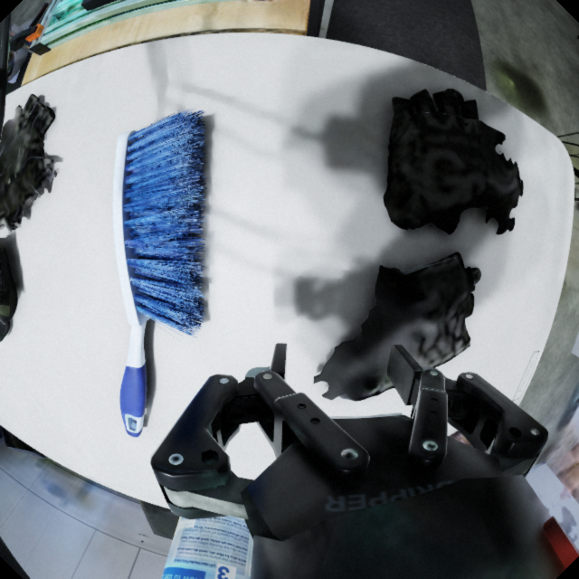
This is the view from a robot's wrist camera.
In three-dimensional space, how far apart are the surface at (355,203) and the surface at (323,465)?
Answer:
Roughly 18.0 centimetres.
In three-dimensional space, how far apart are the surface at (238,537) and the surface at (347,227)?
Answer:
Roughly 33.2 centimetres.
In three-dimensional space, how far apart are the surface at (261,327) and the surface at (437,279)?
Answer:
Roughly 14.6 centimetres.
